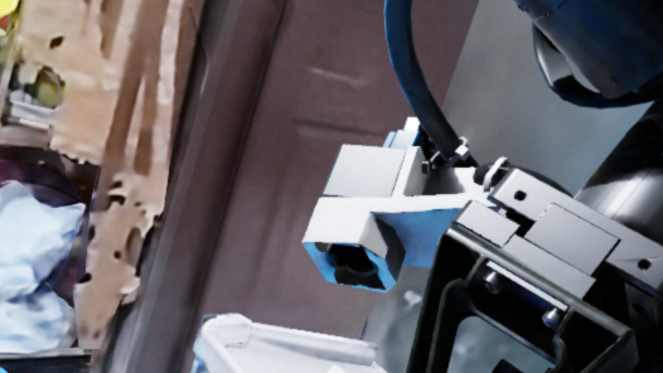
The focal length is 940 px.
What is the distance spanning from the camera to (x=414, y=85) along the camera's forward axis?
34.5 centimetres

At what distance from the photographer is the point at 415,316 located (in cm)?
152.4

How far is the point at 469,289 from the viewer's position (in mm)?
262

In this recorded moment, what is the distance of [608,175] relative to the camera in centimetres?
30.2

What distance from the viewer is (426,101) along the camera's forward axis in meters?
0.35

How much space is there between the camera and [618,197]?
292 millimetres

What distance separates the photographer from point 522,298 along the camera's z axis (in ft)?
0.85
